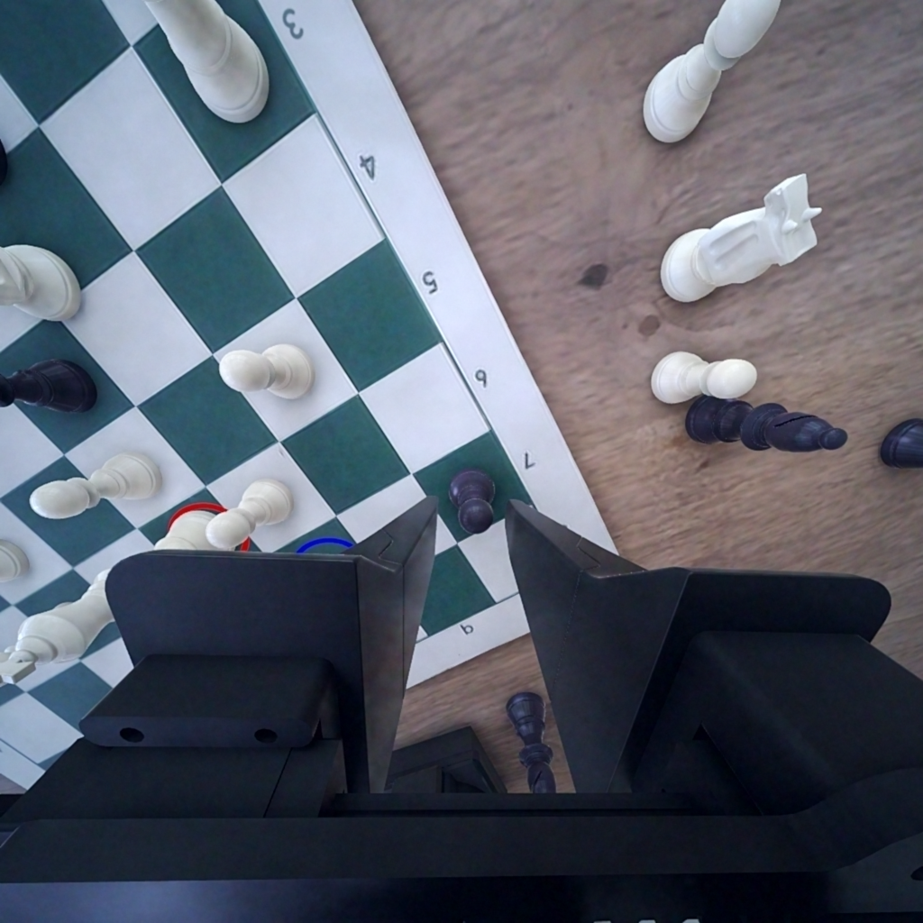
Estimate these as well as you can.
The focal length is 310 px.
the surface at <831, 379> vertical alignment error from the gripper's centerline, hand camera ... Up 4.4 cm.
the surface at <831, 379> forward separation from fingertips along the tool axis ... 2.8 cm.
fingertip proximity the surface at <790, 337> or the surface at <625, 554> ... The surface at <625, 554>.
